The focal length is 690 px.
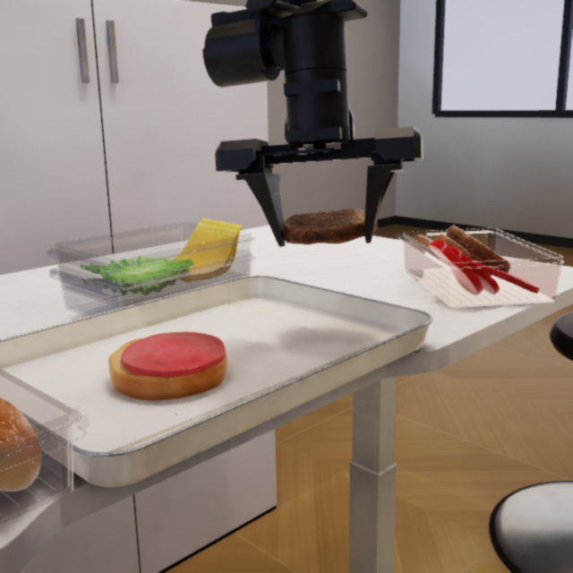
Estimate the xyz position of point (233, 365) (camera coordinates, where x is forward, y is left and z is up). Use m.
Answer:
(0.598, 0.046, -0.069)

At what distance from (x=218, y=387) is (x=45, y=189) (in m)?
0.81

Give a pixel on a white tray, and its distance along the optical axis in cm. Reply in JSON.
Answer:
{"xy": [338, 312], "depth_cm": 72.8}

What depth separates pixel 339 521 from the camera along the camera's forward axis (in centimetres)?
177.6

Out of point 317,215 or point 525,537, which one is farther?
point 525,537

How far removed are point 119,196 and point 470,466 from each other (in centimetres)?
131.9

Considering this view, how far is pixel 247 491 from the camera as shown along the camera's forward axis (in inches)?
68.61

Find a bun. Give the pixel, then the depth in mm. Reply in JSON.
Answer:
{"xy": [130, 382], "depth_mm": 531}

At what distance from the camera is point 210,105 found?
1.45 m

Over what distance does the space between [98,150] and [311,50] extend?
0.79m

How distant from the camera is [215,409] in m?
0.52

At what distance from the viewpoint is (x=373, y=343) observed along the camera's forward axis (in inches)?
25.71

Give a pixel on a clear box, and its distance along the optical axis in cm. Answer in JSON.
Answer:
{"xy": [137, 246], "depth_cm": 84.3}

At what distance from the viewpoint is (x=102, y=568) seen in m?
1.46

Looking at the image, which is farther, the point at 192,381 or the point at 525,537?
the point at 525,537

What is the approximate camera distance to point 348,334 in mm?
679

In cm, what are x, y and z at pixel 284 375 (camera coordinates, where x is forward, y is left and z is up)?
(57.5, 0.2, -7.4)

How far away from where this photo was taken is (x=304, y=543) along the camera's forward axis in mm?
1693

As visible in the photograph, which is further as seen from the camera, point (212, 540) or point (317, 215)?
point (212, 540)

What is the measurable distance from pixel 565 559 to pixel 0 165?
1.46 m
